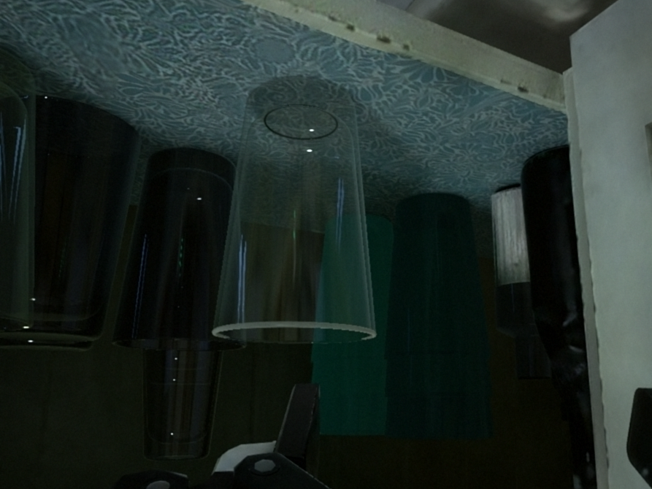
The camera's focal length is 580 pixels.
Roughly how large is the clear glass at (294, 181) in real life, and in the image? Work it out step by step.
True size: about 15.3 cm
Endpoints: (294, 77), (294, 343)
Size in pixels = 343 - 77 = 266 px
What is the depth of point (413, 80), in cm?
31.8
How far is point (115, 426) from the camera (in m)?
0.48
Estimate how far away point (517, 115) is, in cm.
35.7
